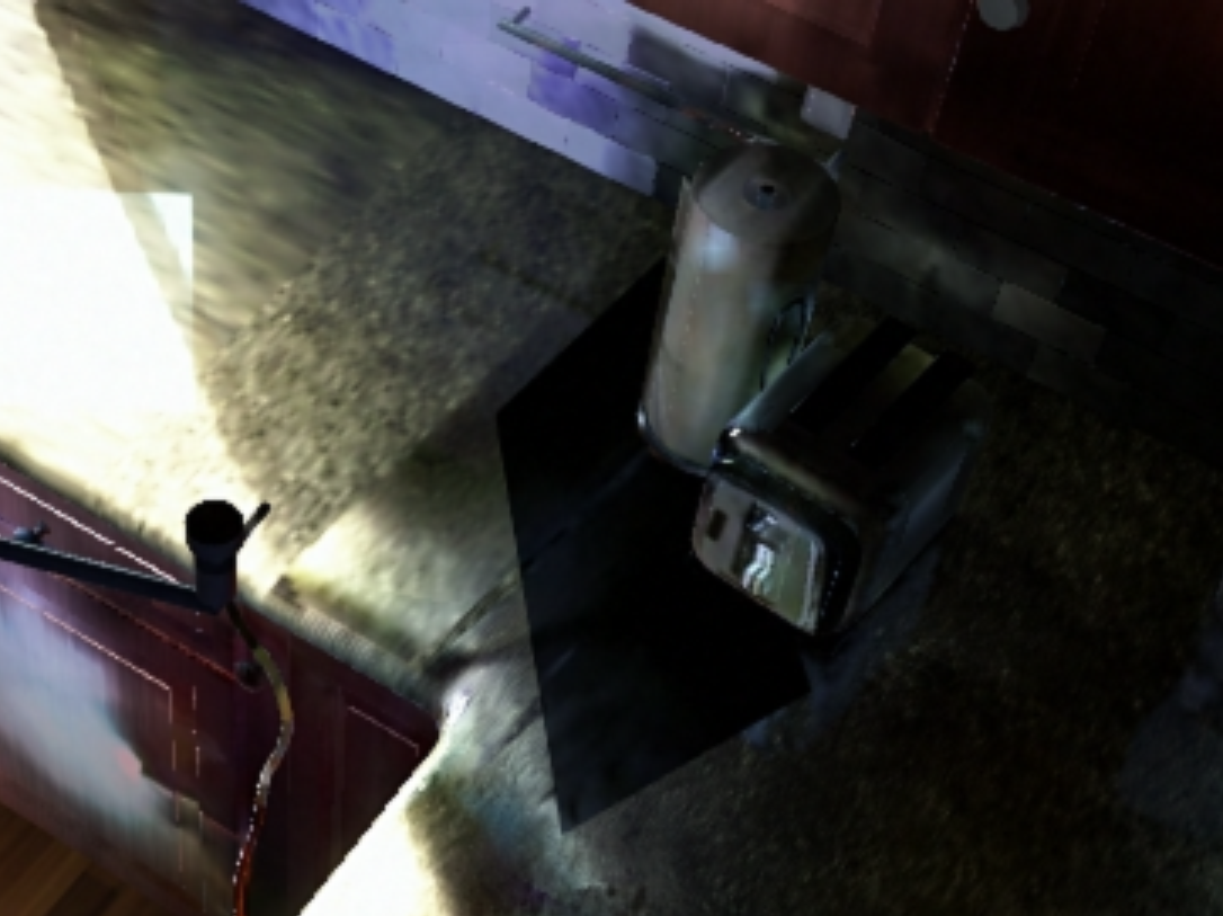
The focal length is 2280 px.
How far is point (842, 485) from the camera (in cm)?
179.8
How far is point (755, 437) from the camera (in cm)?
182.6
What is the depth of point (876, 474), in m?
1.805
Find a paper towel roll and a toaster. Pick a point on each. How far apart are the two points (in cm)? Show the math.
Paper towel roll: at (707, 322), depth ≈ 188.8 cm
Toaster: at (795, 458), depth ≈ 181.4 cm
Difference across the image ≈ 13.1 cm
Depth difference = 188.8 - 181.4 = 7.4 cm
Distance = √(difference across the image² + depth difference²) = √(13.1² + 7.4²) = 15.0 cm
